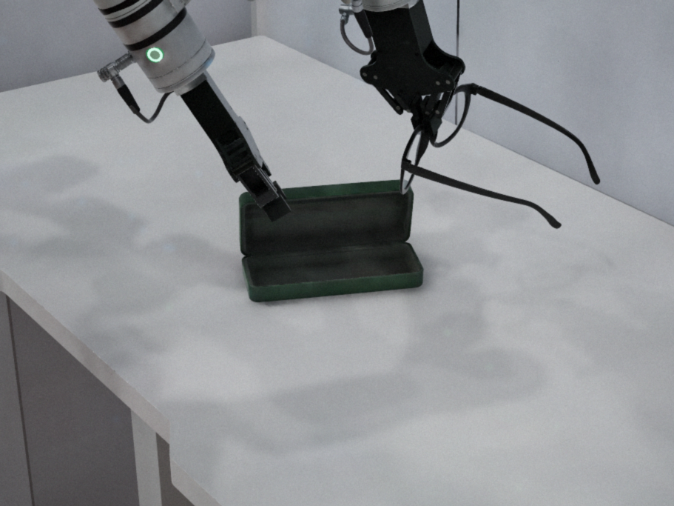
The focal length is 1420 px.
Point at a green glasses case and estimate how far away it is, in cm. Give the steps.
Pixel: (359, 254)
Endpoints: (240, 248), (410, 232)
Span in the image = sqrt((410 - 240)^2 + (248 - 232)^2) = 171 px
Actual span ≈ 16.1 cm
Distance from the camera = focal length * actual span / span in the image = 1420 * 16.1 / 171 = 133.7 cm
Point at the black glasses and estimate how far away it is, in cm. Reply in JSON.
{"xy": [417, 138], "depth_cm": 124.1}
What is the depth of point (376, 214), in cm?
133.7
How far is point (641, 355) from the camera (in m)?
1.196
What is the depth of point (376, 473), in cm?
104.4
